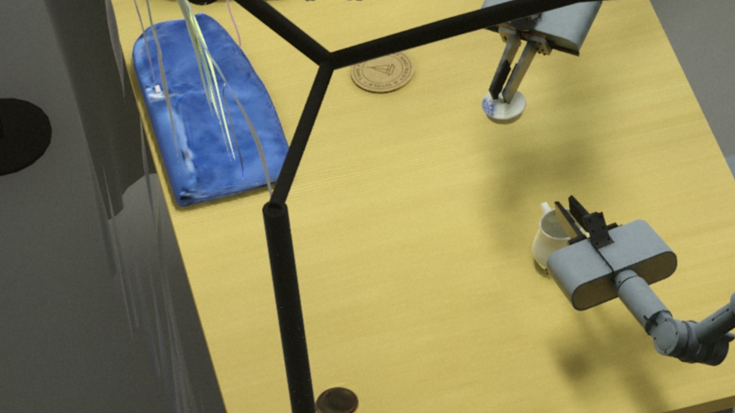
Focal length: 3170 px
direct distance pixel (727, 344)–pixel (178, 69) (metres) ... 1.05
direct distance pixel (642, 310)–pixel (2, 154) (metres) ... 1.94
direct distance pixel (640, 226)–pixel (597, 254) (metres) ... 0.08
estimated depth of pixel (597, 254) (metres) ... 4.30
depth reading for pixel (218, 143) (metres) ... 4.70
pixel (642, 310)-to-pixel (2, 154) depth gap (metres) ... 1.62
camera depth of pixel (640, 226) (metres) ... 4.33
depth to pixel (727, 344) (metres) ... 4.21
